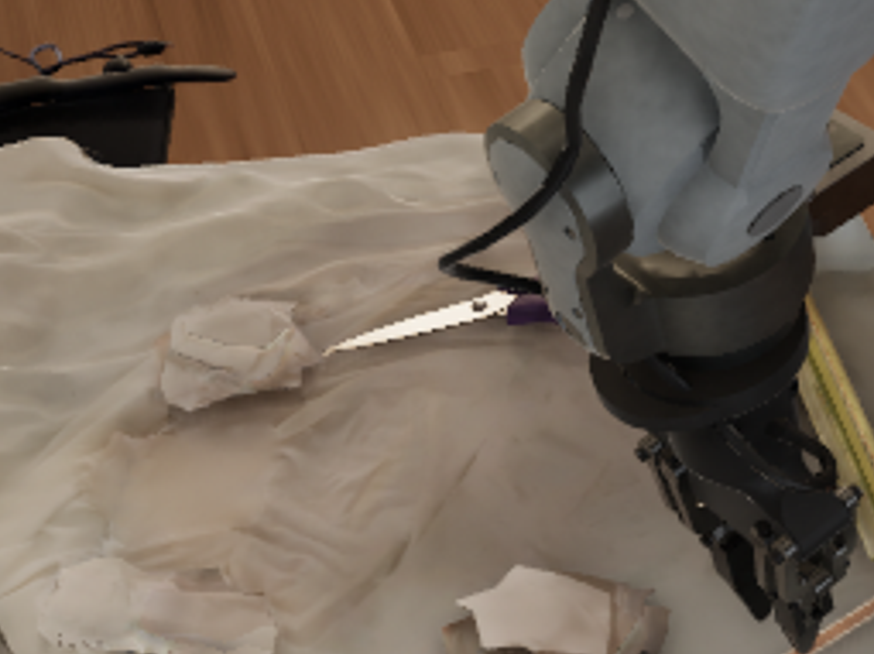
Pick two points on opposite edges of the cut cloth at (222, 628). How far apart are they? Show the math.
Physical size ~ 6.2 cm
Edge pixels: (144, 609), (274, 642)
Apparent size = sqrt((274 - 144)**2 + (642 - 609)**2) = 134 px
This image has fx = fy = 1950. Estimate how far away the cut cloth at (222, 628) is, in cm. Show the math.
Depth = focal length * physical size / apparent size = 1950 * 6.2 / 134 = 90.2 cm
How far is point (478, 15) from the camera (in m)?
2.706
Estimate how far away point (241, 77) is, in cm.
265.6
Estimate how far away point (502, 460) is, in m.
0.984
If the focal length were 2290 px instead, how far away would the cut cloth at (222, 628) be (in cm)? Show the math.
Depth = focal length * physical size / apparent size = 2290 * 6.2 / 134 = 106.0 cm
